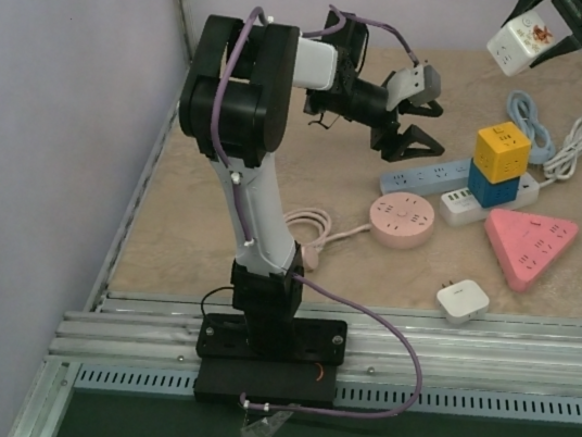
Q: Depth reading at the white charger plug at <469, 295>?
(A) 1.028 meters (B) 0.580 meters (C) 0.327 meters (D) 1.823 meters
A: A
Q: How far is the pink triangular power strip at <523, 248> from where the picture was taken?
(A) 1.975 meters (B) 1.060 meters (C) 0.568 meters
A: B
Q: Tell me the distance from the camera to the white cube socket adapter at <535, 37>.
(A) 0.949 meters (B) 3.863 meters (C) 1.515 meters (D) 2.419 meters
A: A
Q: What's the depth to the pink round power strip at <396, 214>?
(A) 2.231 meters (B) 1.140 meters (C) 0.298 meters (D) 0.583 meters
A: B
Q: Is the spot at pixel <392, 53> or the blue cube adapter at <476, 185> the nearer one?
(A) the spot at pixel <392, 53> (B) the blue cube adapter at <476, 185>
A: B
